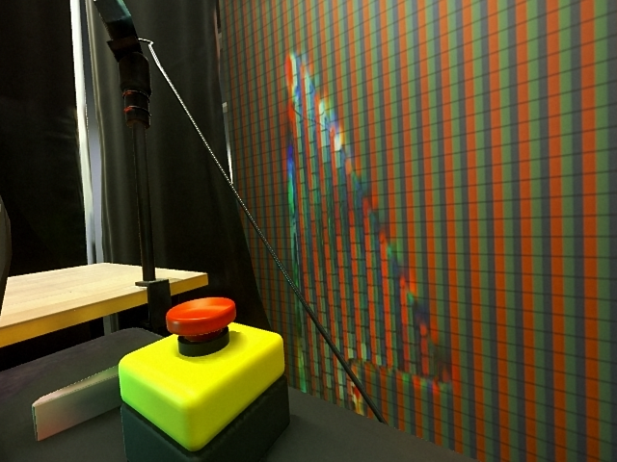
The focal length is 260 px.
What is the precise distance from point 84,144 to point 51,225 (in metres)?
0.356

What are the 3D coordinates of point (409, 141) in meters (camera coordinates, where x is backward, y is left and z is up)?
(-0.605, -0.224, 0.203)

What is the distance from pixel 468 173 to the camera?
0.553 meters

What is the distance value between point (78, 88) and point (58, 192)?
1.480 ft

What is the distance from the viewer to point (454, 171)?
565 mm

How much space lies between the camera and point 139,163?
1.567ft

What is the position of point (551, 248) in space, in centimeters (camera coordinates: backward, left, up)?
(-49.8, -42.8, -3.2)

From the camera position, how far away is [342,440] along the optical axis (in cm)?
15.8

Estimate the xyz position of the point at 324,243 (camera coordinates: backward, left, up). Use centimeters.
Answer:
(-73.8, -4.1, -3.8)

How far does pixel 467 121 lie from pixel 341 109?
285mm

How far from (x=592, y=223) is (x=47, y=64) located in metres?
1.700

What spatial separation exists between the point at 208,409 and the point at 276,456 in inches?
2.57

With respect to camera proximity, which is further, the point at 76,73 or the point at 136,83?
the point at 76,73

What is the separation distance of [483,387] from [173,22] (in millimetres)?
1120

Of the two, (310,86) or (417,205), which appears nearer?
(417,205)

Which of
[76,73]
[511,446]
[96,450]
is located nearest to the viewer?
[96,450]

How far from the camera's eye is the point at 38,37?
0.913 m

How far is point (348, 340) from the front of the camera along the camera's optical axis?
28.24 inches

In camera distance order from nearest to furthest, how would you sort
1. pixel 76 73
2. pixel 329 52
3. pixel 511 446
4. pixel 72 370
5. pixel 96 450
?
1. pixel 96 450
2. pixel 72 370
3. pixel 511 446
4. pixel 329 52
5. pixel 76 73

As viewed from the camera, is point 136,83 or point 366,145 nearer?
point 136,83

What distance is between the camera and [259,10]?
796 mm

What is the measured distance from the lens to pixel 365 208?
668 millimetres

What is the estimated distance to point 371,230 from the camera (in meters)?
0.664
